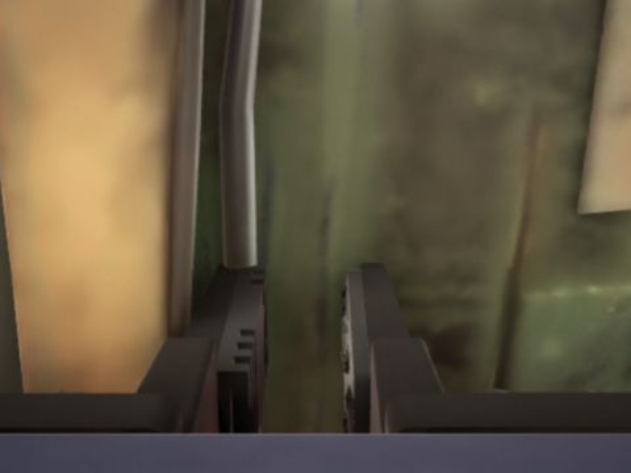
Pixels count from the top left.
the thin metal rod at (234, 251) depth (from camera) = 14.4 centimetres
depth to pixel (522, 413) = 8.0 centimetres
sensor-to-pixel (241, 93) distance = 13.6 centimetres
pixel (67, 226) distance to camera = 11.7 centimetres
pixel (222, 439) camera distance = 6.7 centimetres
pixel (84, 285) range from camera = 12.0 centimetres
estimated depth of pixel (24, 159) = 11.5 centimetres
